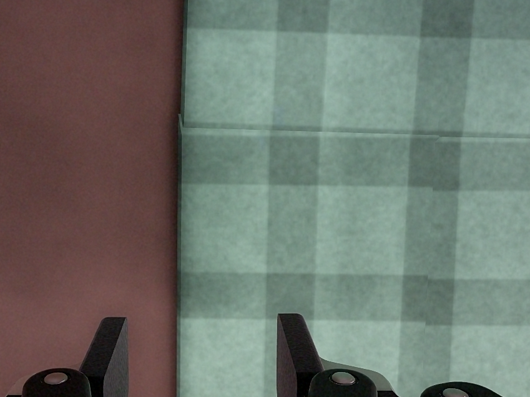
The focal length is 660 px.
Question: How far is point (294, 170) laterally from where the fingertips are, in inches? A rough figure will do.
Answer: 1 inch to the right

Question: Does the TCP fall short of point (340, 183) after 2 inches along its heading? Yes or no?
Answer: no

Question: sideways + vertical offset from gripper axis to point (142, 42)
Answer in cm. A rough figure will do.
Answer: 2 centimetres to the left, then 8 centimetres up

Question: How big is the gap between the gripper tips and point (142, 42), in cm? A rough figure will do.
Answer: 9 centimetres

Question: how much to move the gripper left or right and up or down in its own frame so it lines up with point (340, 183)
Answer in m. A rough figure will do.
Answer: 0.04 metres to the right, then 0.04 metres up

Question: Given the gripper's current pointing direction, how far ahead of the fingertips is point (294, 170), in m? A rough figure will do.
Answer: 0.03 metres

